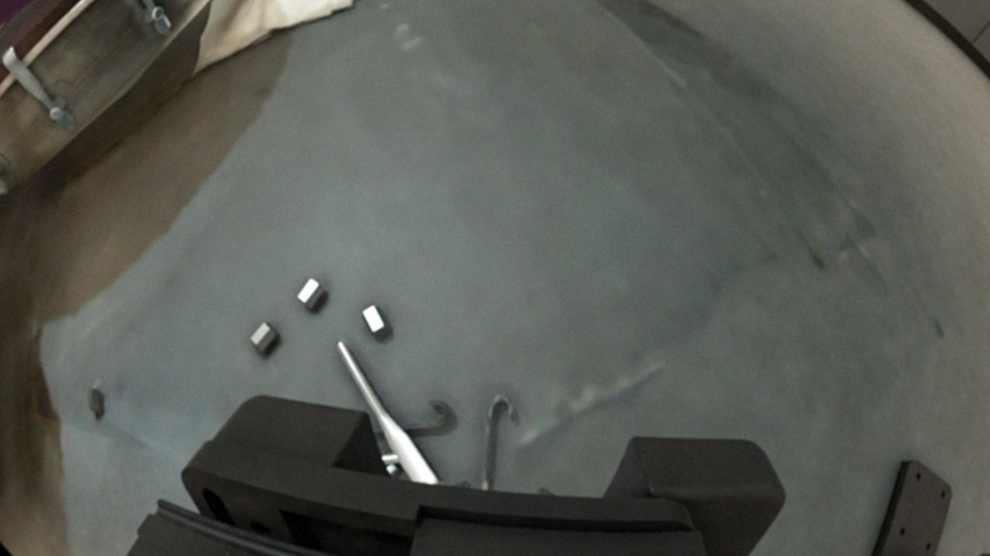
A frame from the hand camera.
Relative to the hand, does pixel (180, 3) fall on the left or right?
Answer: left
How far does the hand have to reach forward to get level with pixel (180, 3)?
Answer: 179mm
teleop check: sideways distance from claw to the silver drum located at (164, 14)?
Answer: left: 283mm
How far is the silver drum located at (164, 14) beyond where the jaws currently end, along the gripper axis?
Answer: 164mm
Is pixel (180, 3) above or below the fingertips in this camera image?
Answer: above
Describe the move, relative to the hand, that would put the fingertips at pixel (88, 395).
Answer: left: 300mm; up: 1mm; forward: 25mm
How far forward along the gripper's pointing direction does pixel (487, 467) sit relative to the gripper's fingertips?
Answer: 34mm
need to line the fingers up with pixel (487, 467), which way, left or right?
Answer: left
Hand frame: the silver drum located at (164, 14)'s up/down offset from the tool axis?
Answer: up: 262mm
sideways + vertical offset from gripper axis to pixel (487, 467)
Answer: left: 11mm; down: 22mm
